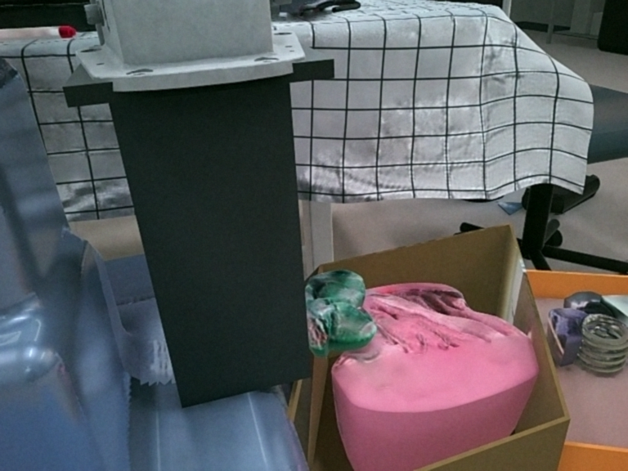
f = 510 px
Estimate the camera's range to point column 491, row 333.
Depth: 69.8 cm.
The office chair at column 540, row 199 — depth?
Depth: 118.7 cm.
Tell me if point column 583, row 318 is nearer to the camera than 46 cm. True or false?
false
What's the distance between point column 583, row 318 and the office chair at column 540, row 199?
About 50.7 cm, straight-line.
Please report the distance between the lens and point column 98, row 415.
Point column 98, row 415 sits about 40.6 cm away.
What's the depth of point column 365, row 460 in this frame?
Estimated at 63.8 cm.
